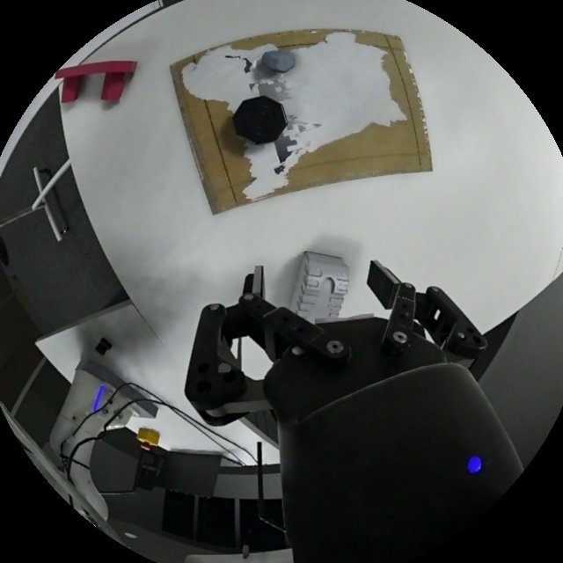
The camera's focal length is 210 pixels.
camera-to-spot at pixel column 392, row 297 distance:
12.9cm
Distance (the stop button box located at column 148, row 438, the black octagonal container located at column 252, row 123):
99.0cm
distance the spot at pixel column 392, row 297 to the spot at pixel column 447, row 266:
27.4cm
